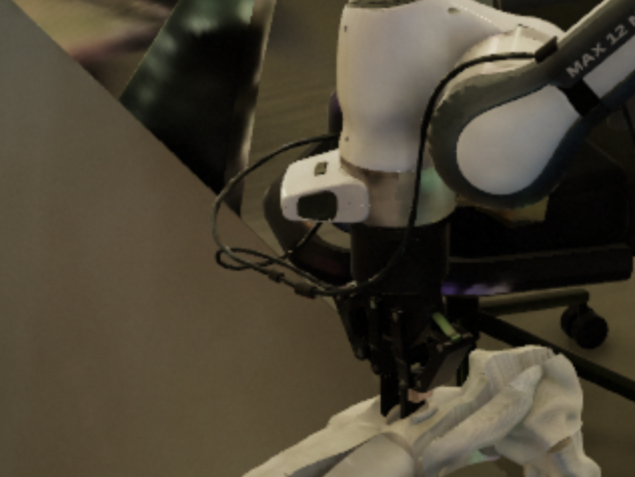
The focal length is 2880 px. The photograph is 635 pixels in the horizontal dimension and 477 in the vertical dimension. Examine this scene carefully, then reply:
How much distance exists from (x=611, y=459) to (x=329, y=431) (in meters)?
1.888

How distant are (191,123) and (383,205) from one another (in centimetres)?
133.2

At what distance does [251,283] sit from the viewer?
302.2 cm

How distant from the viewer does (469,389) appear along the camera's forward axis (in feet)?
7.442

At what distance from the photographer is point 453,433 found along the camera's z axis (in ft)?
7.234

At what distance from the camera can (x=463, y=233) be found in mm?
3788

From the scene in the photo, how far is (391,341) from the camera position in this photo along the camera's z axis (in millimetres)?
2220

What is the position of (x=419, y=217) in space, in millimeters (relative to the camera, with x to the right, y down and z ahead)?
(75, -15, 2124)

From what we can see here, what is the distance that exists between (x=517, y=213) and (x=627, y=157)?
5.570 ft

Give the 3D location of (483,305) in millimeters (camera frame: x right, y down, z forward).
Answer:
(236, 95, 4097)

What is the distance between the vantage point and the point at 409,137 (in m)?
2.098

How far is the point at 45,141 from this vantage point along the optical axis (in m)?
3.375

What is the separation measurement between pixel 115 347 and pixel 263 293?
0.601 feet

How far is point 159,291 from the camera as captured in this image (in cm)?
301.4

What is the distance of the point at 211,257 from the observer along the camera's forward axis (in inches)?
121.33

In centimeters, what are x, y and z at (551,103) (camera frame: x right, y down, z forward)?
(16.1, -9.3, 198.3)
